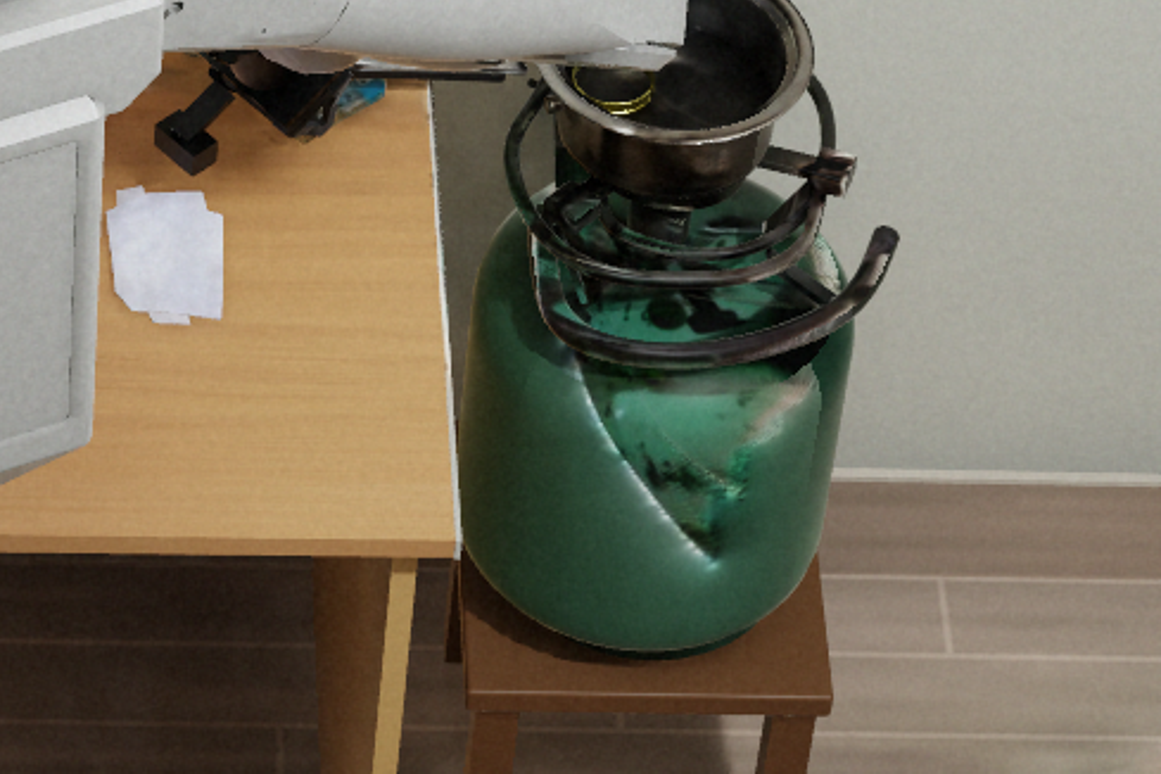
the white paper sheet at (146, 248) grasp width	0.08 meters
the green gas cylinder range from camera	4.62 meters
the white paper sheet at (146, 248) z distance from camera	4.41 meters
